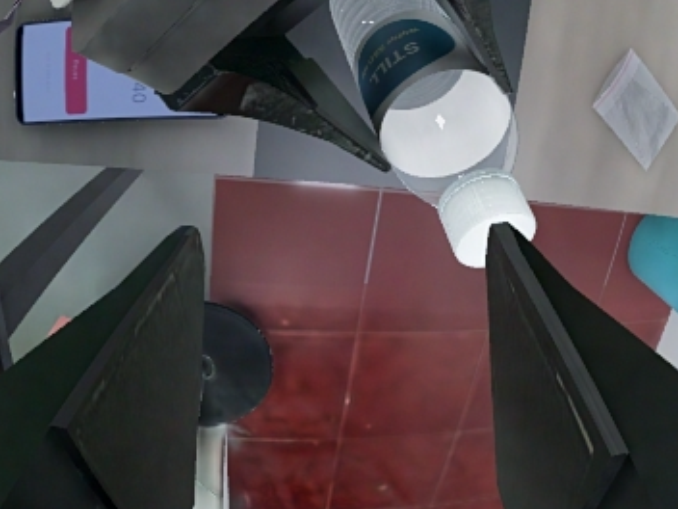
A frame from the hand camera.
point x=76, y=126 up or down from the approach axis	Down
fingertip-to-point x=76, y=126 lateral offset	Left 206 millimetres
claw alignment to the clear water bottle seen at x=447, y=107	Right 36 millimetres / up 19 millimetres
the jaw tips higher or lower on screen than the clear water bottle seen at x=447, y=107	Lower
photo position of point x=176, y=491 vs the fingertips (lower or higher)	Lower
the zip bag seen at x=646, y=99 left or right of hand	Right
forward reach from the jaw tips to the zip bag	306 millimetres
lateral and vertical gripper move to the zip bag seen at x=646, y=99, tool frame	Right 264 millimetres / down 17 millimetres
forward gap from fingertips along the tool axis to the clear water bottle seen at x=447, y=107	84 millimetres
